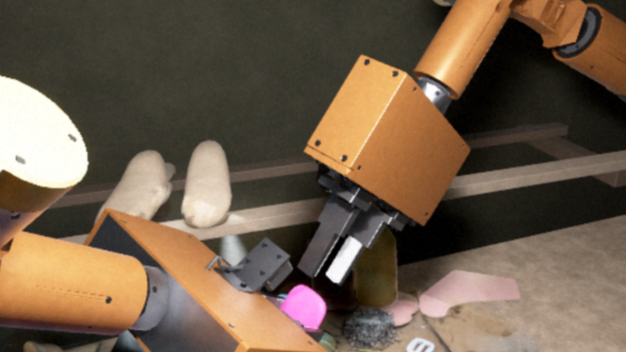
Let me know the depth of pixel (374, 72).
Approx. 0.391 m
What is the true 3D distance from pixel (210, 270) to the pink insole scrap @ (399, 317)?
Approx. 0.625 m
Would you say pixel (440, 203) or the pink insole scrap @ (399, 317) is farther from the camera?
Pixel (440, 203)
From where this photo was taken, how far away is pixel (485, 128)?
Approx. 1.148 m
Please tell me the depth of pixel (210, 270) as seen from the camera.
Approx. 0.371 m
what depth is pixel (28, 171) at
Approx. 0.182 m
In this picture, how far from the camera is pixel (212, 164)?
Approx. 0.833 m
